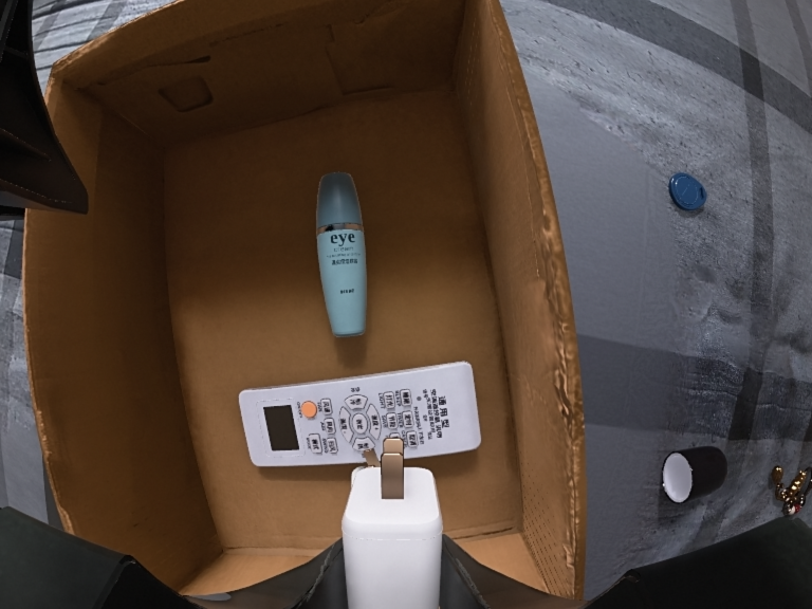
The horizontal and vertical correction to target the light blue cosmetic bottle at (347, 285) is 2.6 cm left and 4.3 cm up.
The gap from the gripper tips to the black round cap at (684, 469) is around 23.2 cm.
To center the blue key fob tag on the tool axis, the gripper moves 20.7 cm right and 9.6 cm up.
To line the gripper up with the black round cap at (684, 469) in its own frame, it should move 20.0 cm right and 8.1 cm down.
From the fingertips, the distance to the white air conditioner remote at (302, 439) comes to 10.9 cm.
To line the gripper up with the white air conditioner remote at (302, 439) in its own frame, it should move 5.3 cm left and 3.7 cm down.
